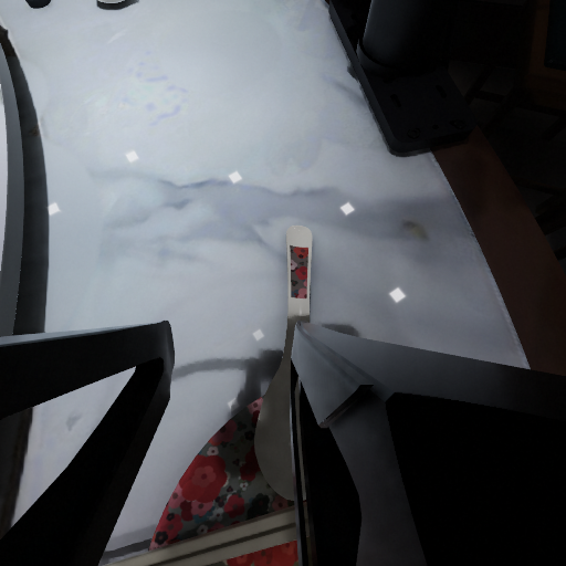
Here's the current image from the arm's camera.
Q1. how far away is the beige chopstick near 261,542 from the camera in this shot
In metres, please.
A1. 0.119

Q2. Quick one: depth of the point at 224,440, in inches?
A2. 5.4

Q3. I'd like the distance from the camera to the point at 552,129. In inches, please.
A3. 42.5

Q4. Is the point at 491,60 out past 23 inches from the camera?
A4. yes

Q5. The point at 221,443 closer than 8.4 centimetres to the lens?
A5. no

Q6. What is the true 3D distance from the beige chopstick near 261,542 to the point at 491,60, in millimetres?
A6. 1468

